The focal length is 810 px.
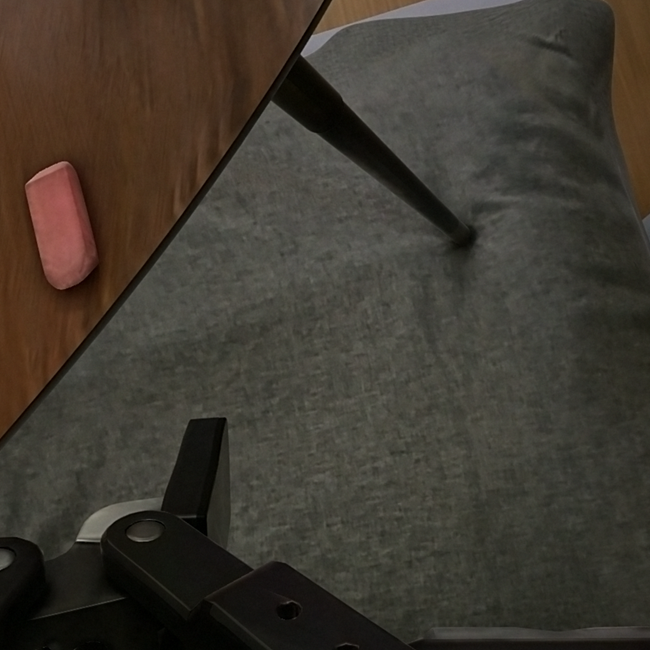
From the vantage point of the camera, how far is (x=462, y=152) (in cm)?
84.8

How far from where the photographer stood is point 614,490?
2.405ft

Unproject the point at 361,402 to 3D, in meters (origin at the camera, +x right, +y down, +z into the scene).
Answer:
(0.035, 0.075, 0.795)

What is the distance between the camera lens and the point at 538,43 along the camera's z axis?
0.856 metres

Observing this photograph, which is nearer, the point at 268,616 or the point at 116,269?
the point at 268,616

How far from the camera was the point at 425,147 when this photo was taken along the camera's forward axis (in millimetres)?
857

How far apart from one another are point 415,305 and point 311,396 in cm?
13.8

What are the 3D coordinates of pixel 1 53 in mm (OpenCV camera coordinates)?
(-150, -126, 368)

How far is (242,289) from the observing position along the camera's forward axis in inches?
33.42

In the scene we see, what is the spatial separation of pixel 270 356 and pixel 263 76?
0.517 m

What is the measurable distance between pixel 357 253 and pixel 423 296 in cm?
8.4

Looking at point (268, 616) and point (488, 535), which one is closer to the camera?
point (268, 616)

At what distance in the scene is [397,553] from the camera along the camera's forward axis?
0.743m

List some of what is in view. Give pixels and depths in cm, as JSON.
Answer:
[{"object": "pink eraser", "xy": [51, 215], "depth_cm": 32.9}]

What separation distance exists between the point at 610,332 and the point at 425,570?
0.286 m

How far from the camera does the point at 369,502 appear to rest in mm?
767

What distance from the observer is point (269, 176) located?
34.77 inches

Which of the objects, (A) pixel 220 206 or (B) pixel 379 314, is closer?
(B) pixel 379 314
